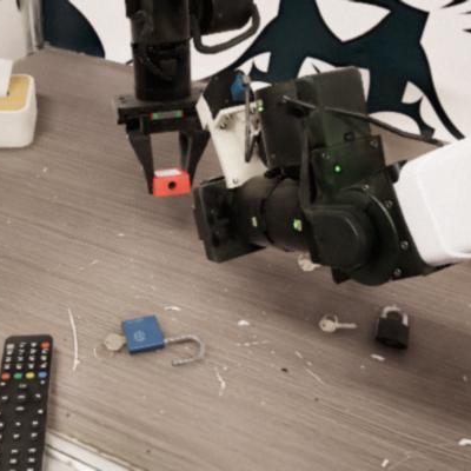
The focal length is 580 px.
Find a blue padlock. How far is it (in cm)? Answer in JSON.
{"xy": [143, 327], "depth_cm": 57.7}
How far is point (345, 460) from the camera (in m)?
0.493
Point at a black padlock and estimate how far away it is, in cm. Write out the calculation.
Location: (391, 330)
Edge pixels: (376, 324), (409, 330)
Size in the image = sqrt((409 - 376)^2 + (330 - 324)^2) = 34 px
Real size ≈ 3.3 cm
Depth = focal length * real size / size in the image = 580 * 3.3 / 34 = 56.3 cm
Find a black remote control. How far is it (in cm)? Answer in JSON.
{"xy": [19, 450], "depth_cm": 46.1}
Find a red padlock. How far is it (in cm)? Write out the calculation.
Location: (174, 180)
Edge pixels: (153, 184), (189, 179)
Size in the image = sqrt((189 - 153)^2 + (184 - 179)^2) = 36 px
Real size ≈ 3.9 cm
Depth = focal length * real size / size in the image = 580 * 3.9 / 36 = 62.8 cm
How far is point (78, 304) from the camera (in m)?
0.619
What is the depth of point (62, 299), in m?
0.623
